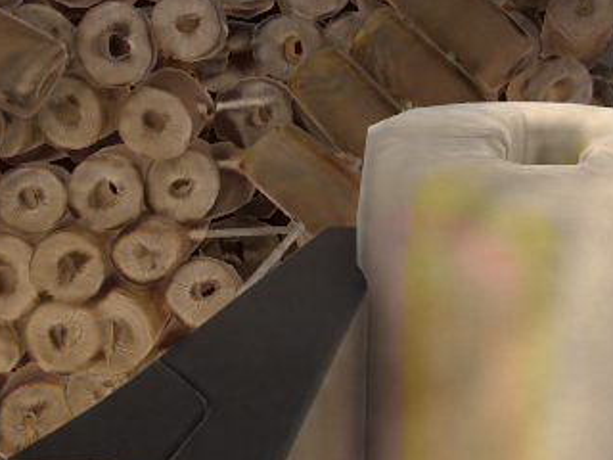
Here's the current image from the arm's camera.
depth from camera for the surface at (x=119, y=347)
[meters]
0.332 meters
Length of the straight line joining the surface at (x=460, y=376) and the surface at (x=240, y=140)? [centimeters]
26.4 centimeters
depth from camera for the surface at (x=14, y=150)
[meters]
0.327 meters
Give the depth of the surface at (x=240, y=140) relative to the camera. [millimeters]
347 millimeters
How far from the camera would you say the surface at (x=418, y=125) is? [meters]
0.096 meters
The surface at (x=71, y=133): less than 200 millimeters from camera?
no
